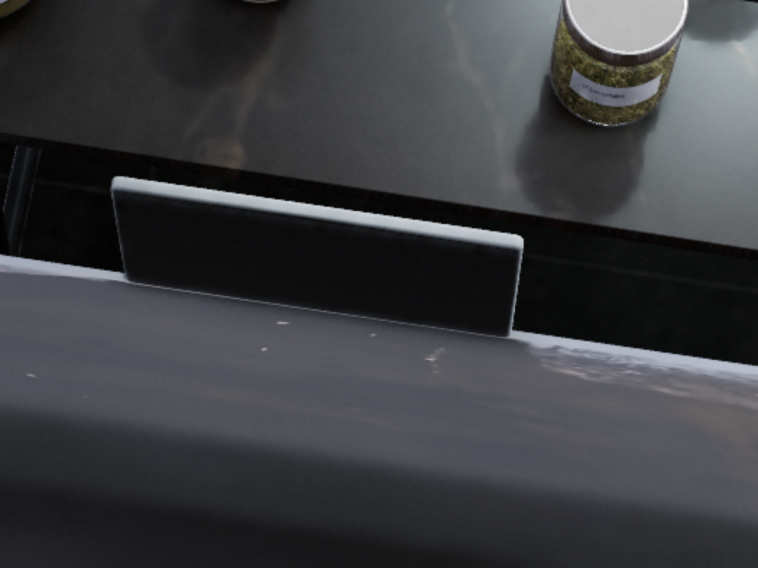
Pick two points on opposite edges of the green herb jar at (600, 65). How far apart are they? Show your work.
Physical size ≈ 7.8 cm
Endpoints: (551, 53), (669, 83)
Size in pixels = √((669 - 551)² + (83 - 53)²) = 122 px
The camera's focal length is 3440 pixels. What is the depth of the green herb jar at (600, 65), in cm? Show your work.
Distance = focal length · physical size / size in pixels = 3440 · 7.8 / 122 = 219.9 cm
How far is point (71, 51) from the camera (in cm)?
223.8
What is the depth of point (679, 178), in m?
2.230
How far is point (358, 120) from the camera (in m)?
2.232
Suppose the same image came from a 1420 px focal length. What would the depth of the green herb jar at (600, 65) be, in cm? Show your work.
Distance = focal length · physical size / size in pixels = 1420 · 7.8 / 122 = 90.8 cm
